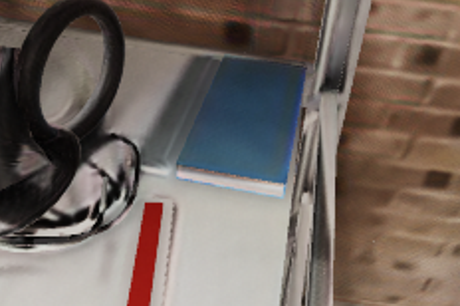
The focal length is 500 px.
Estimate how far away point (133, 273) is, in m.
0.393
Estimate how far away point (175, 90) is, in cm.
60.0
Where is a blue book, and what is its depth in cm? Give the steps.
Position in the image: (232, 128)
Edge pixels: (196, 115), (295, 133)
Apparent size = √((295 − 196)² + (133 − 115)²) = 101 px
Actual size ≈ 10.6 cm
Depth = focal length × actual size / apparent size = 500 × 10.6 / 101 = 52.5 cm
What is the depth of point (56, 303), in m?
0.373
